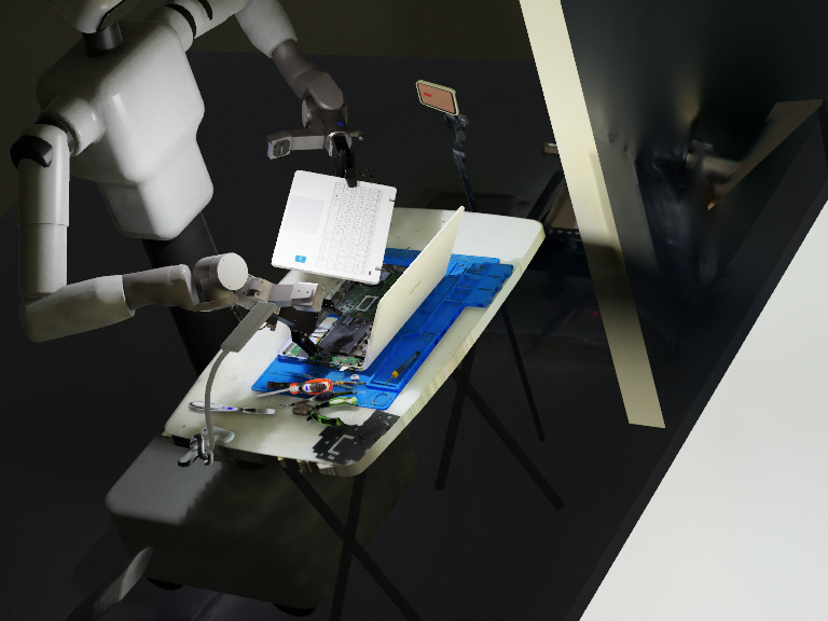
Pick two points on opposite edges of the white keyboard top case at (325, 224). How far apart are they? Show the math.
Physical span ≈ 19.8 cm
Opposite edges: (283, 217), (387, 236)
Span in pixels = √((387 - 283)² + (236 - 217)²) = 106 px
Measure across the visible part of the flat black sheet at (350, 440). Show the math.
Physical span ≈ 13.7 cm
Opposite edges: (312, 452), (388, 429)
Span in pixels = √((388 - 312)² + (452 - 429)²) = 79 px
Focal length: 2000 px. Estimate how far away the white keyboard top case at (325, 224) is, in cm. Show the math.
Depth = focal length × physical span / span in pixels = 2000 × 19.8 / 106 = 373.6 cm
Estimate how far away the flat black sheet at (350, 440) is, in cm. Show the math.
Depth = focal length × physical span / span in pixels = 2000 × 13.7 / 79 = 346.8 cm
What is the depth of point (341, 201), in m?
3.832
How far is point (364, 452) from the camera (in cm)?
344.4
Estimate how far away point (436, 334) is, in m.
3.671
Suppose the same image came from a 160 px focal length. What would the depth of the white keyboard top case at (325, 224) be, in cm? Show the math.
Depth = focal length × physical span / span in pixels = 160 × 19.8 / 106 = 29.9 cm
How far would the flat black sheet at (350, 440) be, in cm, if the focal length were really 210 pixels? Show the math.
Depth = focal length × physical span / span in pixels = 210 × 13.7 / 79 = 36.4 cm
